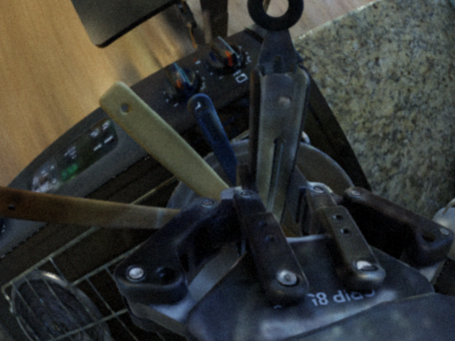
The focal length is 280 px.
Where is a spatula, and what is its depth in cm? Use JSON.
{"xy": [219, 143], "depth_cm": 22.4}
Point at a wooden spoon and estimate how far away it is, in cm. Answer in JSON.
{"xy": [132, 121], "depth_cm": 18.8}
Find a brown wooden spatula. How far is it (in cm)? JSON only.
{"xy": [52, 213], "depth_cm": 16.5}
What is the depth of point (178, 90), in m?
0.370
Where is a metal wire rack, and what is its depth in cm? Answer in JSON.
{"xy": [50, 258], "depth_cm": 37.9}
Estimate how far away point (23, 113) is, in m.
1.272
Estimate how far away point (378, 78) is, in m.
0.381
